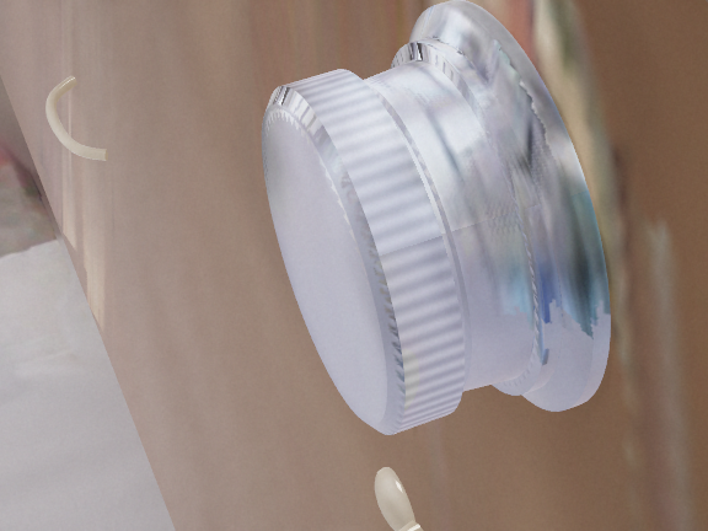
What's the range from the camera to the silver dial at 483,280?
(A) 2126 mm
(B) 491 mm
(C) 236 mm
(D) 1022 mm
C
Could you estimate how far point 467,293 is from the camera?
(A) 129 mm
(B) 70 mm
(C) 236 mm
C
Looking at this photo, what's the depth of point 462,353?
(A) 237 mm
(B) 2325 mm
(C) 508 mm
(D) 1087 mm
A
